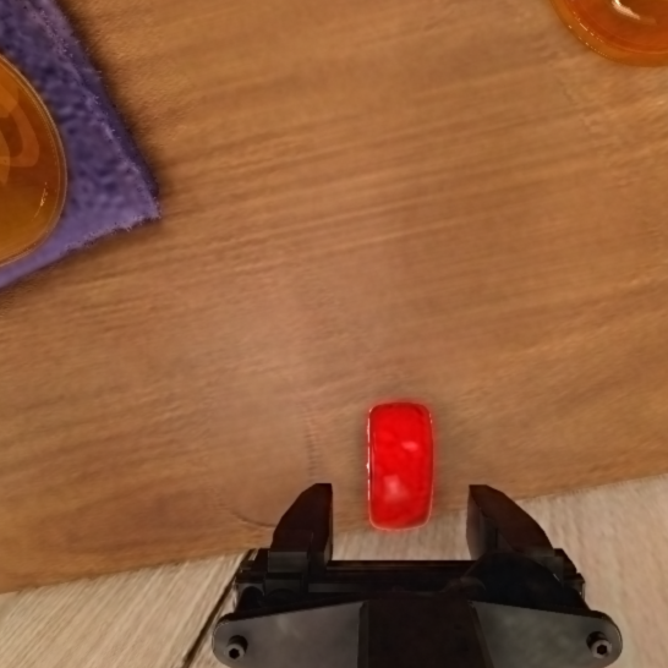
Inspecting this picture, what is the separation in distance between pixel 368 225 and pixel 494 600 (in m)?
0.13

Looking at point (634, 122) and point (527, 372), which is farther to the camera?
point (527, 372)

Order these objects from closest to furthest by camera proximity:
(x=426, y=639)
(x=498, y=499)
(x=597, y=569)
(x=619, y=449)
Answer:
(x=426, y=639) < (x=498, y=499) < (x=597, y=569) < (x=619, y=449)

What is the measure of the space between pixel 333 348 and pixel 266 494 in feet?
0.28

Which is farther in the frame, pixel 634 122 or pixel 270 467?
pixel 270 467

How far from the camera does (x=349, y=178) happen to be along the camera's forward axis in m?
0.19

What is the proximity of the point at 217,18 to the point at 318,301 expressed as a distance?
110 millimetres

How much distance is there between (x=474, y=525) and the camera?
0.17 m

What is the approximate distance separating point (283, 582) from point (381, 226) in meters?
0.13

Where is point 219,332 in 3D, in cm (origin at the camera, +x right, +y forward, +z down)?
(-4.8, 21.4, -0.1)

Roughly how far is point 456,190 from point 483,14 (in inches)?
2.40

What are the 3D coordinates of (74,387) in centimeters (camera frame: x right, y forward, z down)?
(-11.5, 22.9, 2.3)

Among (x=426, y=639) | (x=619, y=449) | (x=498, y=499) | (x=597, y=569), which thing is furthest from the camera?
(x=619, y=449)

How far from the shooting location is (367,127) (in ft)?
0.59

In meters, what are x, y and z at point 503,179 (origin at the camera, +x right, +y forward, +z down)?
(0.066, 0.182, -0.060)

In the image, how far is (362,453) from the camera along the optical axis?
0.760ft

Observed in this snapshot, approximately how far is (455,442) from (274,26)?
0.19 metres

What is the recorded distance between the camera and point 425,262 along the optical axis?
0.20m

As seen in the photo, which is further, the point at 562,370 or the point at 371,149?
the point at 562,370

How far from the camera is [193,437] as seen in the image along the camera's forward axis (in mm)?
234

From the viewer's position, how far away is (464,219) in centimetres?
18.9

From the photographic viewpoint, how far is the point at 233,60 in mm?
175

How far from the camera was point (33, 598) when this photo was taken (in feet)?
0.88
